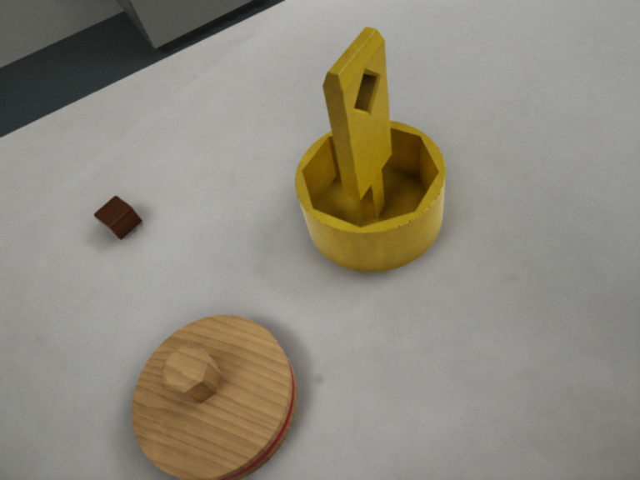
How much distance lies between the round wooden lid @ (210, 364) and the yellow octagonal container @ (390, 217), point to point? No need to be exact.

Roughly 11 cm.

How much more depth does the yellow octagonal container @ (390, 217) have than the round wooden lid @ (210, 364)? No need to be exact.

Something like 6 cm.

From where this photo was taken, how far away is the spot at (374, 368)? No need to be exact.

Depth: 19 cm.

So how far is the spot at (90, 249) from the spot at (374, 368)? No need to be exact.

~16 cm

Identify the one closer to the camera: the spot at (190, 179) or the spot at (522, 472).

The spot at (522, 472) is in front.

